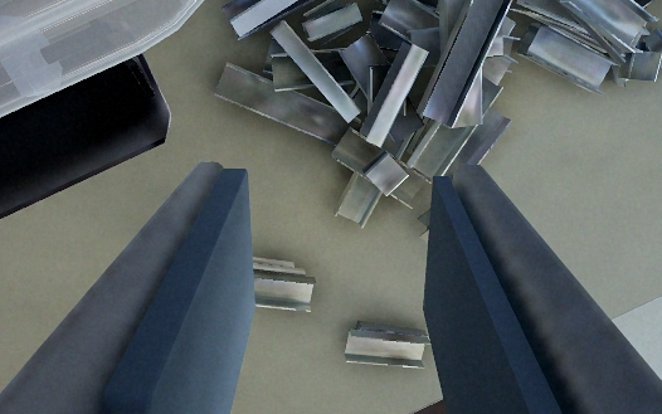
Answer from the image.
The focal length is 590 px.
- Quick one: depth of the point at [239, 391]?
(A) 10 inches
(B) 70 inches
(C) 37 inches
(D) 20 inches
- (A)
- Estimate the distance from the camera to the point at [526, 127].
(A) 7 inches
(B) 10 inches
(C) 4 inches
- (B)
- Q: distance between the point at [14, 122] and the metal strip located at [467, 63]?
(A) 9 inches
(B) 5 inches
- (B)
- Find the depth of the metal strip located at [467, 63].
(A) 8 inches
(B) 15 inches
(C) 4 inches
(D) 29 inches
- (A)
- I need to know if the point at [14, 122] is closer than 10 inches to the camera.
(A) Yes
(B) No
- (A)
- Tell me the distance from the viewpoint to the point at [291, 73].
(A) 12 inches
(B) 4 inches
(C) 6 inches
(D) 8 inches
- (D)
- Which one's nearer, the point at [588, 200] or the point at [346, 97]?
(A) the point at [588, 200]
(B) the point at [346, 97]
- (B)
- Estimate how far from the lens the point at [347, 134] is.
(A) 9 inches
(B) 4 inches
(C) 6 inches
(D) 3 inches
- (A)
